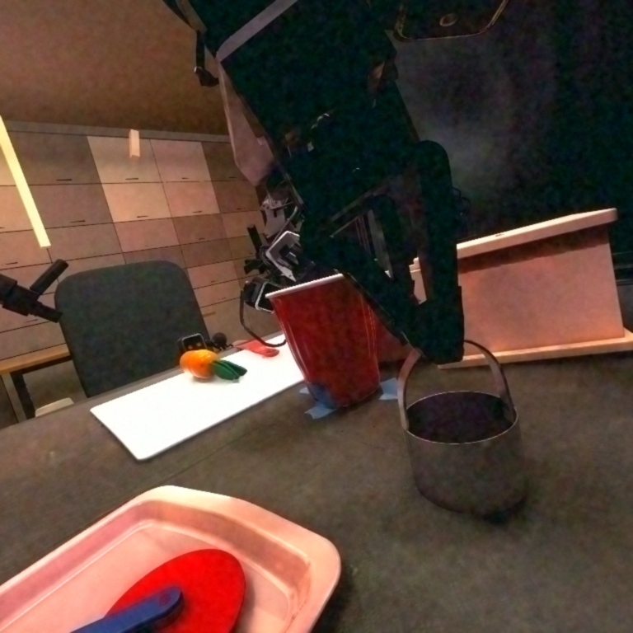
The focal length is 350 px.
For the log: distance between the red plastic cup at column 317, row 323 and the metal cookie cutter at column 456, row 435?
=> 12.9 cm.
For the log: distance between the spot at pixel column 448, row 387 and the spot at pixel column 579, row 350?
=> 10.7 cm.
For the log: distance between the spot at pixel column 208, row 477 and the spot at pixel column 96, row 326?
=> 108.7 cm.
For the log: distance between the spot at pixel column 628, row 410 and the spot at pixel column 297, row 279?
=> 33.8 cm.
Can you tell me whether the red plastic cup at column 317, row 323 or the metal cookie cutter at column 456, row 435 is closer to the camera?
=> The metal cookie cutter.
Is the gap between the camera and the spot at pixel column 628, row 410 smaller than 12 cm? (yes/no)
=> No.
